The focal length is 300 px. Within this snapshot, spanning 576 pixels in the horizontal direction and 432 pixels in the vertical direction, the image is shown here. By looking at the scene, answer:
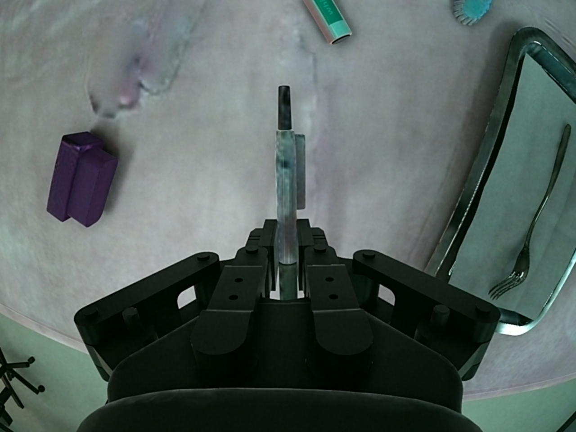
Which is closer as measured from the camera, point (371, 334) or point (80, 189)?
point (371, 334)

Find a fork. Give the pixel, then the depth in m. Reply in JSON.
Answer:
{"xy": [520, 271], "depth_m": 0.200}

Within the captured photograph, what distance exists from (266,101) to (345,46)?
0.210 feet

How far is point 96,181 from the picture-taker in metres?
0.172

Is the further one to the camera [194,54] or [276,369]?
[194,54]

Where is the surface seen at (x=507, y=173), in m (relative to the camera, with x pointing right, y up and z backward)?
(0.170, 0.033, -0.186)

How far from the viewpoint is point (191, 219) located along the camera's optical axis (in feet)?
0.688

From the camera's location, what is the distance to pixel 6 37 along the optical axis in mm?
153

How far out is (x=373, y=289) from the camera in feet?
0.350

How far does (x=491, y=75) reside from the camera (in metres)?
0.171

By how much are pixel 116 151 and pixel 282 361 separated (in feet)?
0.653

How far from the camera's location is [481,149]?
17.2cm

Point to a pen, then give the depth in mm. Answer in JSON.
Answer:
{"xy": [286, 208], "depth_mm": 145}

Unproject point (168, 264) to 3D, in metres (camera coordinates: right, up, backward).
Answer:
(-0.096, -0.039, -0.222)

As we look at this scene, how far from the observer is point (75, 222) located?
212 mm

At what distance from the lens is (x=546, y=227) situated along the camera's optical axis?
204mm

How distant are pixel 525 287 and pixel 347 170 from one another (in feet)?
0.727

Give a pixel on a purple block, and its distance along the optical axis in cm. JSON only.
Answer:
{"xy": [79, 177], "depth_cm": 17.0}

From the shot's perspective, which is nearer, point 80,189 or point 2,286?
point 80,189

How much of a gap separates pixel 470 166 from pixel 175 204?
0.222 m
